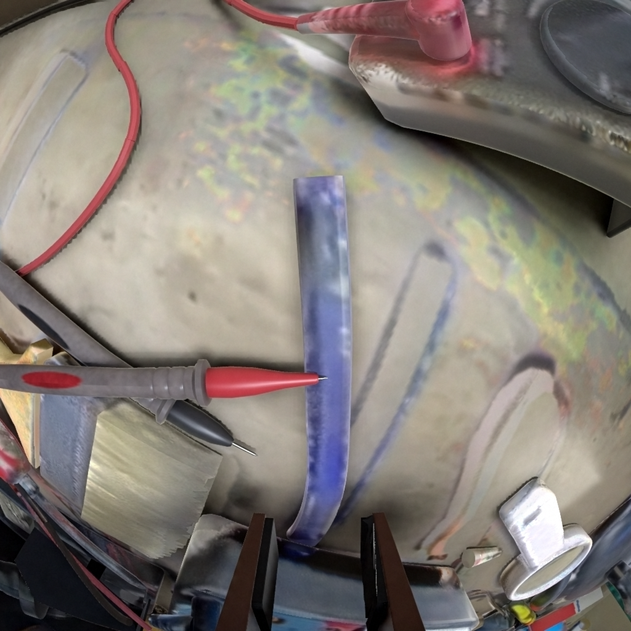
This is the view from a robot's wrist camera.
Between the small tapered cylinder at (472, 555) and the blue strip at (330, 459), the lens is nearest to the blue strip.
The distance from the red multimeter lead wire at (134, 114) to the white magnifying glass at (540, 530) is 252 millimeters.
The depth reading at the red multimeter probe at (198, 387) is 84 millimeters.
